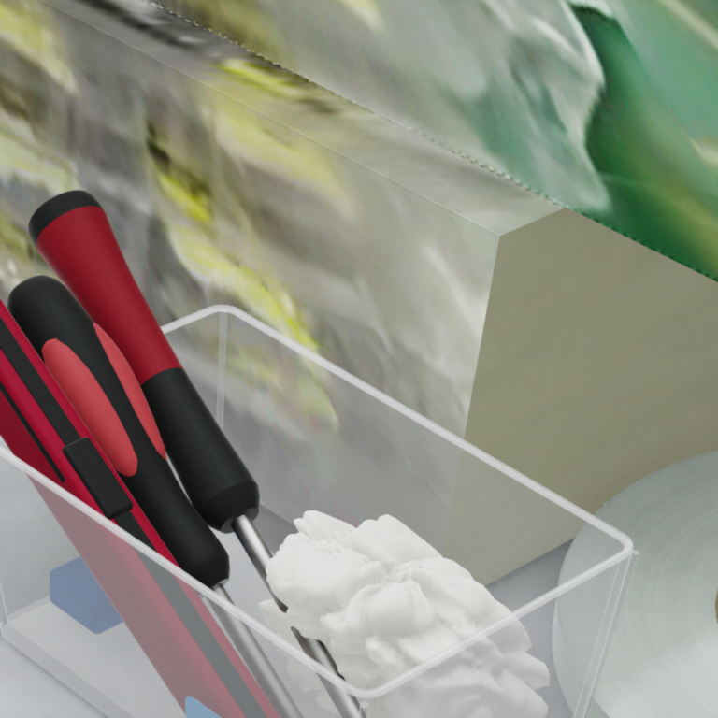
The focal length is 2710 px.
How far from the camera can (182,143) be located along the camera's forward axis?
2.013 ft

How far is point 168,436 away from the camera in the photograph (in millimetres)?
569

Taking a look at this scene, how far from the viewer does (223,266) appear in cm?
61.8

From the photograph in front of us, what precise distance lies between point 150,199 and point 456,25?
0.373ft

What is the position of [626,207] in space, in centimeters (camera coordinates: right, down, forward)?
(5.2, -2.9, 52.6)

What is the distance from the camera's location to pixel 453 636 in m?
0.54

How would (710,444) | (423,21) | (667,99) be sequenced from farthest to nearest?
(710,444), (423,21), (667,99)

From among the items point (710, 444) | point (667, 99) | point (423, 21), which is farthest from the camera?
point (710, 444)

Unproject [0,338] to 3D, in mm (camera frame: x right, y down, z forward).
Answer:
(-74, -4, 558)

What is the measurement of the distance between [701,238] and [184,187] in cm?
14.9

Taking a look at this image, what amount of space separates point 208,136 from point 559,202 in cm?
10.1

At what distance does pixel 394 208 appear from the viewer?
0.57 meters

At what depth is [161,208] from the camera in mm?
628

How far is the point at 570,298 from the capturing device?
22.76 inches

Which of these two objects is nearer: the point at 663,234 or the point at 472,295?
the point at 663,234

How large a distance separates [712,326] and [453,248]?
96 mm

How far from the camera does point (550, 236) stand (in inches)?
22.04

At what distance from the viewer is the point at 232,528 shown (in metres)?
0.57

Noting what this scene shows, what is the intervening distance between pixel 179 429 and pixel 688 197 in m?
0.12

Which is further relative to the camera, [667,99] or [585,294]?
[585,294]

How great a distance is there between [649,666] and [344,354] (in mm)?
95

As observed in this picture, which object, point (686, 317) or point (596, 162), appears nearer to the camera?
point (596, 162)

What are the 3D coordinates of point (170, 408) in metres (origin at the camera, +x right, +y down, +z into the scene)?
(-0.040, 0.010, 0.570)
